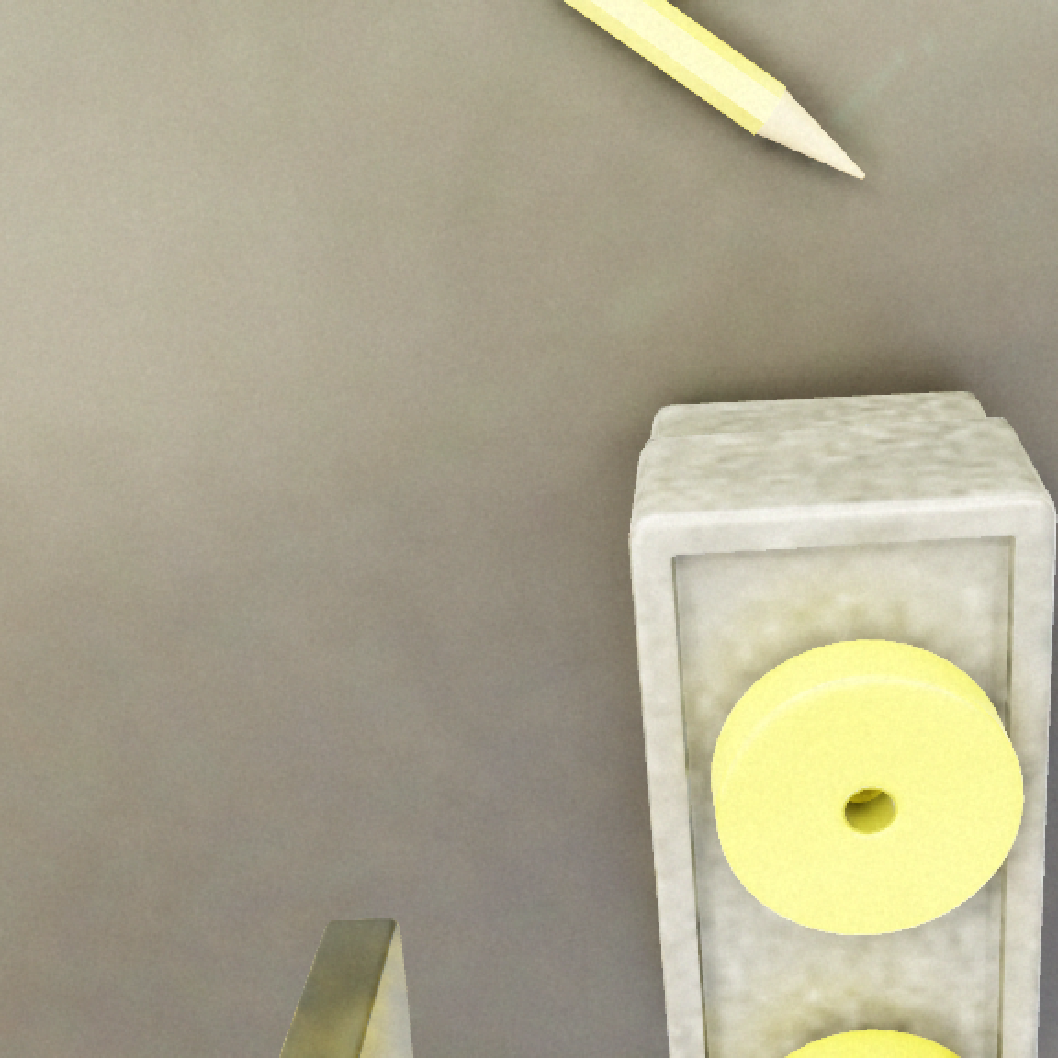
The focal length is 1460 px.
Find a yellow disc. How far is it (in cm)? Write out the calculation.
Location: (809, 807)
Endpoints: (716, 820), (1015, 754)
Span in pixels = √((1015 − 716)² + (820 − 754)²) = 306 px
True span ≈ 3.5 cm
Distance = focal length × true span / span in pixels = 1460 × 3.5 / 306 = 16.7 cm
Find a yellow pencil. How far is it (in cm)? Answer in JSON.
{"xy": [744, 94], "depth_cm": 19.8}
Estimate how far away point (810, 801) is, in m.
0.171
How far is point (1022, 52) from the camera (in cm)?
20.3
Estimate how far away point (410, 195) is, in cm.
21.0
